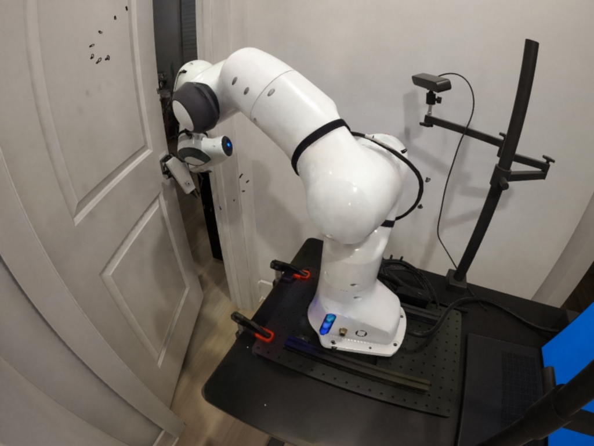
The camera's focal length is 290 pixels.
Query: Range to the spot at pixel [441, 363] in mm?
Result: 541 mm
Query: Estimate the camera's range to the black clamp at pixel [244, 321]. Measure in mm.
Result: 614 mm
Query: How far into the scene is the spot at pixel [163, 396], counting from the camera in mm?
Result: 1057 mm
